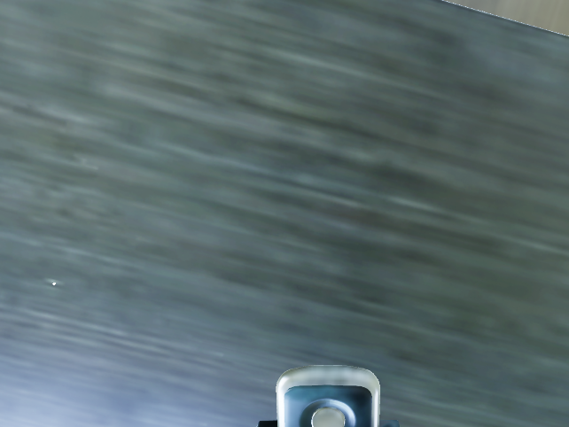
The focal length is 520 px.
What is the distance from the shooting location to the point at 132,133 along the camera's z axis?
208 millimetres

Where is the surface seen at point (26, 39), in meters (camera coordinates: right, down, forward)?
(-0.096, -0.066, 0.202)

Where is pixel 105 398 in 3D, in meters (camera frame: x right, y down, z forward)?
(-0.077, 0.080, 0.239)

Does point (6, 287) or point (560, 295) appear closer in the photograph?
point (560, 295)

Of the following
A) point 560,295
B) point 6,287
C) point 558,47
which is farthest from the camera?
point 6,287

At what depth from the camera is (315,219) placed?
209 millimetres

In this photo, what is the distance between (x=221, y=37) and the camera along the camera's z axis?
0.20 m

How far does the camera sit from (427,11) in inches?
7.25

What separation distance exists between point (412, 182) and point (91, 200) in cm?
12.8

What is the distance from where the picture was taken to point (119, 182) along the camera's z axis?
0.21 m

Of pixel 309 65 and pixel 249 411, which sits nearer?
pixel 309 65

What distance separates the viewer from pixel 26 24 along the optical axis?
0.20m

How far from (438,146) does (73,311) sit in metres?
0.17

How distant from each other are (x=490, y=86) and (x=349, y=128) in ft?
0.18

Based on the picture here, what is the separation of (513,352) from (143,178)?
17.0cm

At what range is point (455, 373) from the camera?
0.724 ft

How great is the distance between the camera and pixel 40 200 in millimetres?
219

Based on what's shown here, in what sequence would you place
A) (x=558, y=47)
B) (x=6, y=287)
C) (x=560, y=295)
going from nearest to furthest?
(x=558, y=47) < (x=560, y=295) < (x=6, y=287)

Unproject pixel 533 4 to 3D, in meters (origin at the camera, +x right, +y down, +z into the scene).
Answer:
(0.441, -0.369, 0.856)

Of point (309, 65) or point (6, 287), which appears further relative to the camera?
point (6, 287)

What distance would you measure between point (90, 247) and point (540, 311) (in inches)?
7.40

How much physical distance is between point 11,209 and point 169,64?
8.8cm

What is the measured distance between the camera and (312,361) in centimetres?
22.6
